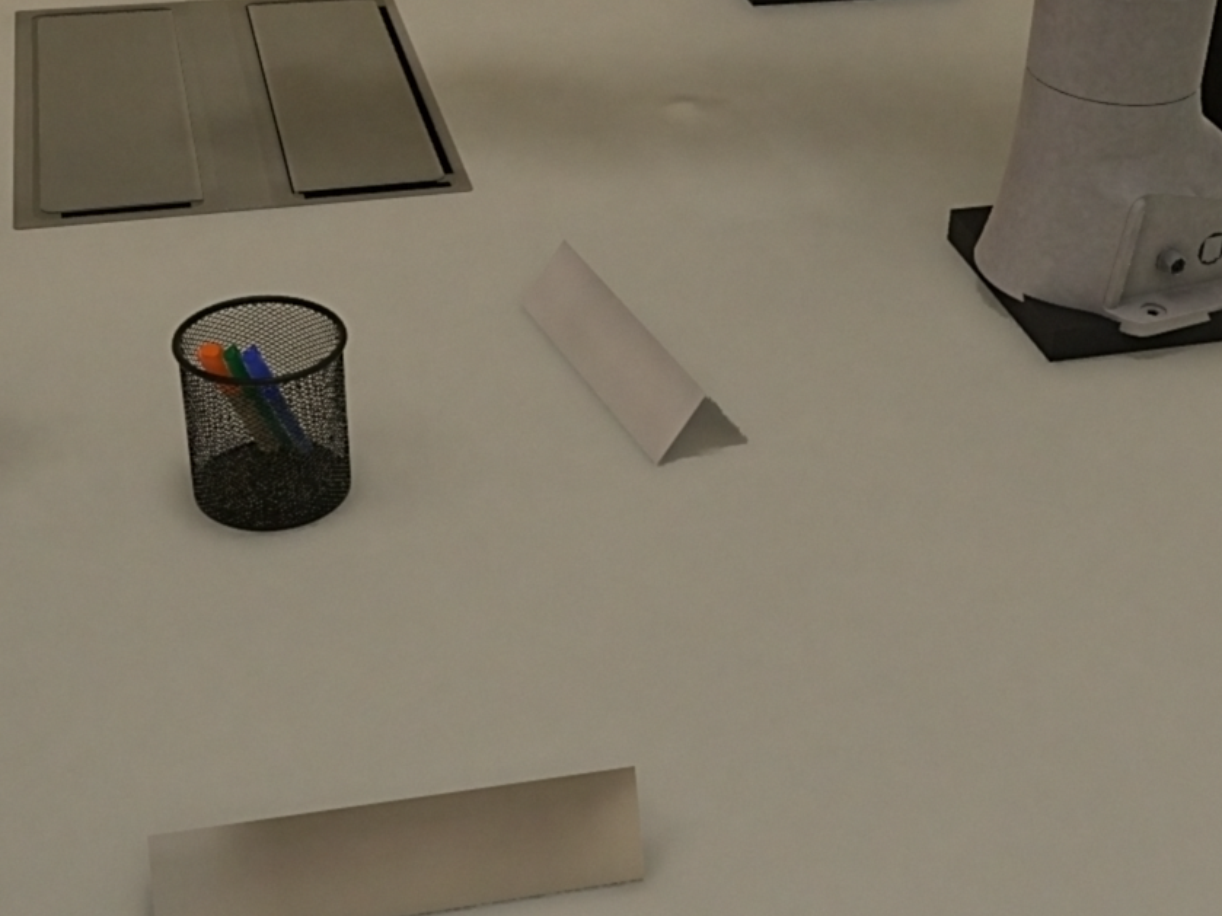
Estimate the physical length of the black mesh pen holder seen at [289, 482] from the picture. (in millimeters) Answer: roughly 128 millimetres
Based on this photo, what's the distance between the grey rectangular panel seen at [334, 123] and the white tent name card seen at [654, 411] (millimeters)? Answer: roughly 480 millimetres
Does the black mesh pen holder seen at [289, 482] fit in 60 millimetres of space side to side? Write 1 for yes and 0 for no. Answer: 0
The black mesh pen holder seen at [289, 482] — depth (millimeters)? Answer: roughly 1029 millimetres
distance from camera to the white tent name card seen at [654, 411] (millimeters)? Answer: roughly 1132 millimetres
